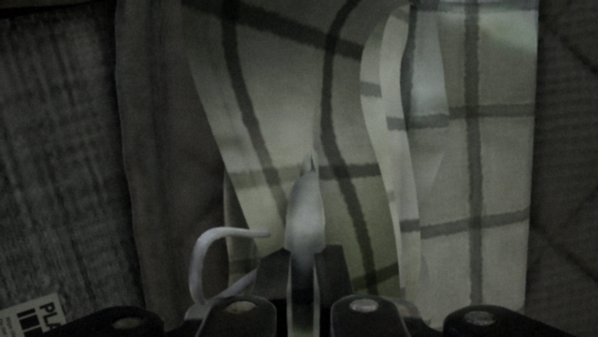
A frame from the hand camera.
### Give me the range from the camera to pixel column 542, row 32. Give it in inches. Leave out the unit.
8.9

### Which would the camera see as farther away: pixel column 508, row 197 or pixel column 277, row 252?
pixel column 508, row 197

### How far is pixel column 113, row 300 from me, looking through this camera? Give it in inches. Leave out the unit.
7.9

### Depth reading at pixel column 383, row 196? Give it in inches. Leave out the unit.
7.6

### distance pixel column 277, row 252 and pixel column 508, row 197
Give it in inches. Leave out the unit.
4.0

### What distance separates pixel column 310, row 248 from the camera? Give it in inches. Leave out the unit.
5.9

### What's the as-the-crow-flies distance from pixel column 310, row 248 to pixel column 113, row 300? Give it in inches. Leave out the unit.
3.1

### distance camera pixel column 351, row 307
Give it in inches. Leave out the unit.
4.5

